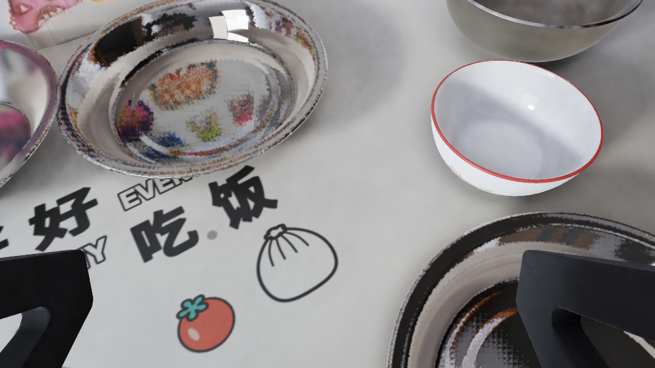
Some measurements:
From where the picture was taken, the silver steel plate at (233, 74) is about 28.6 cm away.
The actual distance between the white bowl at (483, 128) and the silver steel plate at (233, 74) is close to 16.6 cm.
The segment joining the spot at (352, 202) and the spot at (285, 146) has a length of 5.6 cm.
